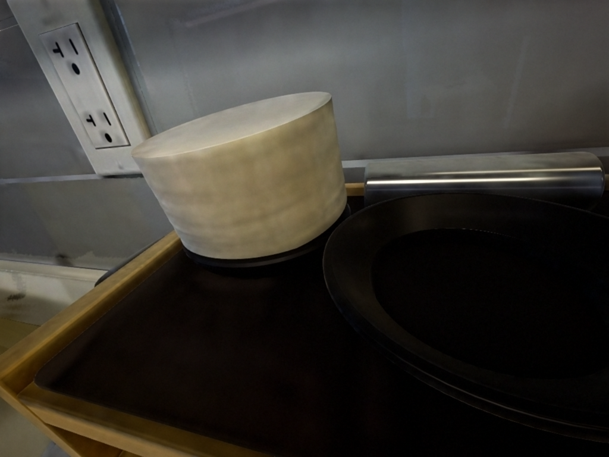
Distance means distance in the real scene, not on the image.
The vector from the point at (212, 147) to the point at (571, 162) has a length of 106 mm.
The range from the camera to the point at (387, 194) is 96 mm.
Along the camera's viewing axis, the point at (208, 229) is 71 mm out.
The 3D distance between the point at (263, 124) and the point at (322, 257) comes to 43 mm.
For the point at (212, 147) versus the point at (571, 162), closer to the camera is the point at (212, 147).
The point at (263, 124) is at a depth of 69 mm.
Going straight from the point at (208, 229) to the point at (387, 194) covers 63 mm.
The distance from the camera to the point at (435, 212) is 83 mm.
